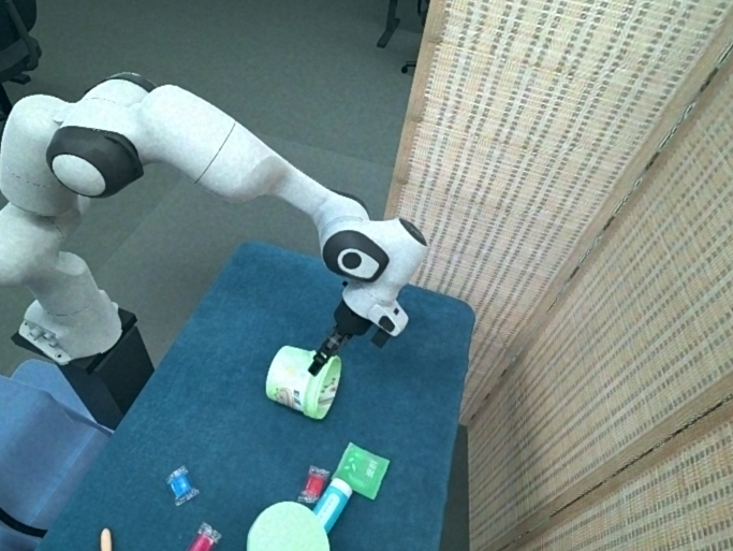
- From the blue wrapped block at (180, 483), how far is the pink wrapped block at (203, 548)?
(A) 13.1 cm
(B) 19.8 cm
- (A)
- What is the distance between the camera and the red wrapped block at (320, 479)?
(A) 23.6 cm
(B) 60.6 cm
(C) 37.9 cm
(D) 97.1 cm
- (D)
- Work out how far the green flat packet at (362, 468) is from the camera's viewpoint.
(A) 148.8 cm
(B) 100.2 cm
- (B)
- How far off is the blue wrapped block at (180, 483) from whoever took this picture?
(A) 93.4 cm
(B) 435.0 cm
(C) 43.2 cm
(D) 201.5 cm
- (A)
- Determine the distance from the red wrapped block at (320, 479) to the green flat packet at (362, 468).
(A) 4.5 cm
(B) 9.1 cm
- (B)
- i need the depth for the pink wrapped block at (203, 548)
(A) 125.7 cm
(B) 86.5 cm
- (B)
